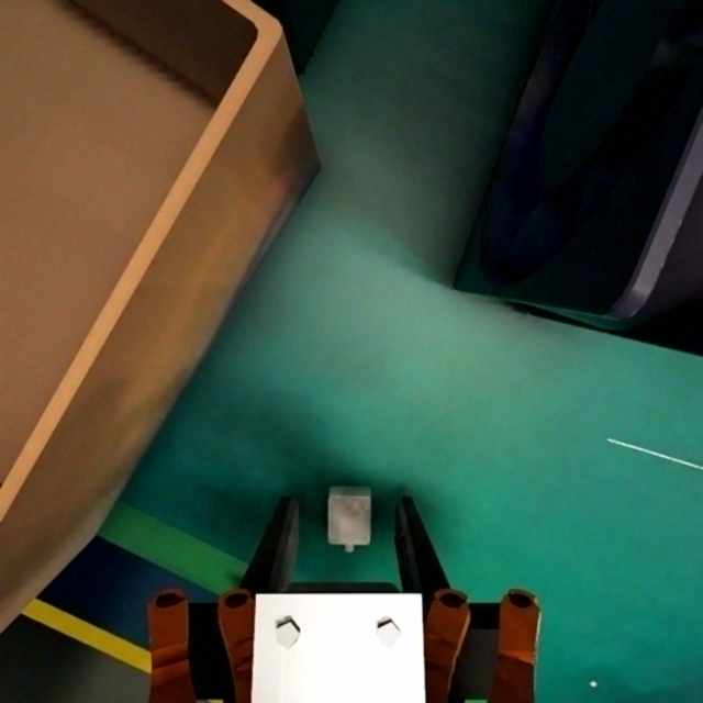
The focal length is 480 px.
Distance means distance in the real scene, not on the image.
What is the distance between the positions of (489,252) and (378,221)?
0.165 ft

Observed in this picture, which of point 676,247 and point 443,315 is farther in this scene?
point 443,315

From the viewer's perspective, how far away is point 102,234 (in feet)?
0.66

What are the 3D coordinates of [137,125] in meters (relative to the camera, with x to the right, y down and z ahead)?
(-0.086, -0.091, 0.194)

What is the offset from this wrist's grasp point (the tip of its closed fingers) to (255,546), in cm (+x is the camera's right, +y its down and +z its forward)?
(-4.3, 1.9, 2.0)

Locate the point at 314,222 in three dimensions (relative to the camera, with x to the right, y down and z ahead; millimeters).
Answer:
(-15, -54, 203)

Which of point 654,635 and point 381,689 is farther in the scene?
point 654,635

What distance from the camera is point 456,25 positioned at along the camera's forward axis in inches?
7.53

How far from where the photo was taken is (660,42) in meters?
0.10

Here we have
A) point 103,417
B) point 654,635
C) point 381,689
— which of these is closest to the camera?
point 381,689

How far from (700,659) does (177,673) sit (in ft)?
0.84

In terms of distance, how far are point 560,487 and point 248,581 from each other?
0.15 m

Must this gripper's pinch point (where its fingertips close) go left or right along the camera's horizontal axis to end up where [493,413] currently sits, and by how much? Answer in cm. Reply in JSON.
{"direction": "right", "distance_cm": 6.6}

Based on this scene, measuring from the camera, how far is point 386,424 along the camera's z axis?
0.22 metres

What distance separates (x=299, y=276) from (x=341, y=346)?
3.5 centimetres

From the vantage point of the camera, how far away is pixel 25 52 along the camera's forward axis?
0.19 meters

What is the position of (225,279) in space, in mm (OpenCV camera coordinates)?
(-42, -24, 160)

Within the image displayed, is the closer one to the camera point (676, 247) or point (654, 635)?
point (676, 247)

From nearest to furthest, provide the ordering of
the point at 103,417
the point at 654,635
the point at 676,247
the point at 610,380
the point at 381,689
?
the point at 381,689, the point at 676,247, the point at 103,417, the point at 610,380, the point at 654,635

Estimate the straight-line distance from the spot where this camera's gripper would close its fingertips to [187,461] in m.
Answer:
0.08

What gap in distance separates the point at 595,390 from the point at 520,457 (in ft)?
0.15

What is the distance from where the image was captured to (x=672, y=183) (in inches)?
2.91

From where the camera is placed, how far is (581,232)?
0.10 metres

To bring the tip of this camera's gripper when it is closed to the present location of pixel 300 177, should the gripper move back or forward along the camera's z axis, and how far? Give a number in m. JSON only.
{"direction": "back", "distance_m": 0.035}

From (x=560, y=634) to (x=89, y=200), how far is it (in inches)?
11.45

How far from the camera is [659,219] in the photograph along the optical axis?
7.5cm

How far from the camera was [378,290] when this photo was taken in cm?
20.8
